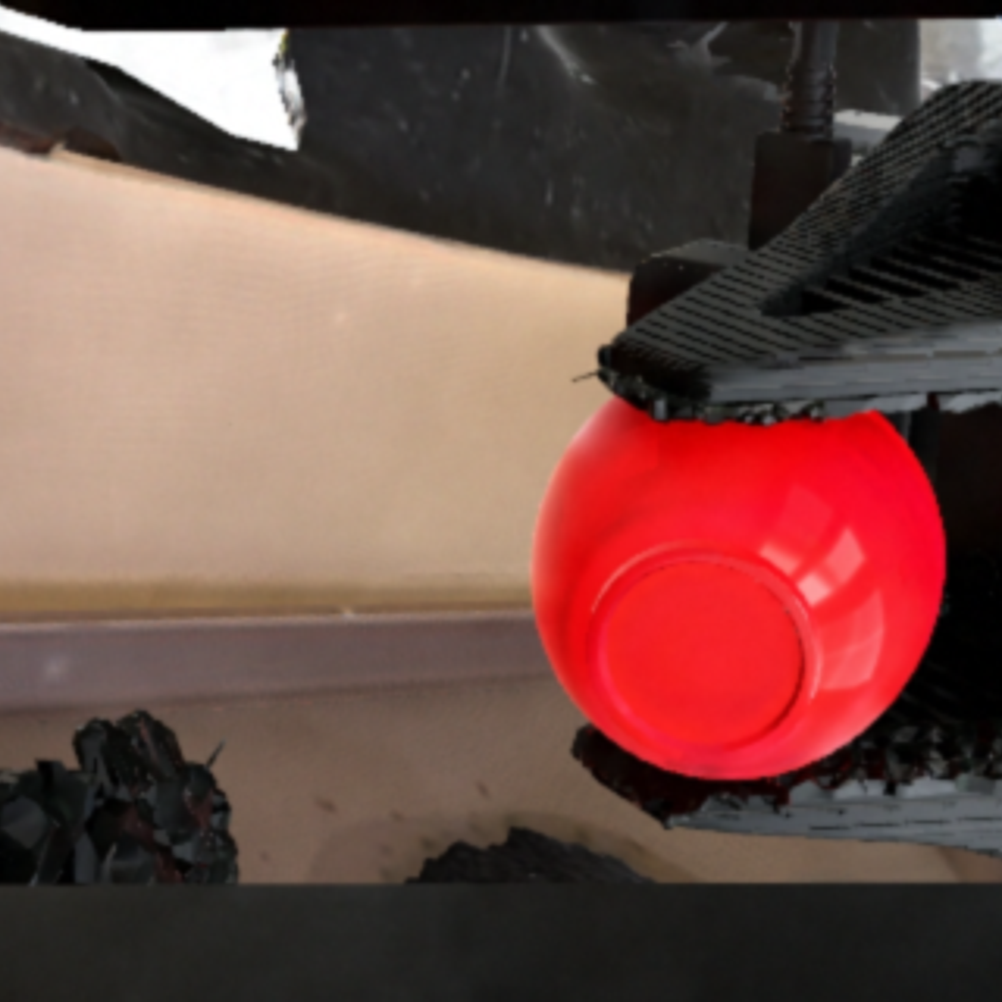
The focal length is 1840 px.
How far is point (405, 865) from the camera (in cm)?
42.4
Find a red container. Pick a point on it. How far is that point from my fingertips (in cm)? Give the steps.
Where the fingertips would meet: at (645, 865), depth ≈ 12.0 cm
Red container: at (712, 552), depth ≈ 15.9 cm
Ahead = object depth - fingertip depth = 15.9 - 12.0 = 3.9 cm
Right of the fingertips ≈ 0.3 cm
Down from the fingertips ≈ -1.9 cm
Straight-line distance = √(ahead² + right² + down²) = √(3.9² + 0.3² + (-1.9)²) = 4.3 cm
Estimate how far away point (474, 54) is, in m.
0.46
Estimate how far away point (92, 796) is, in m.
0.10
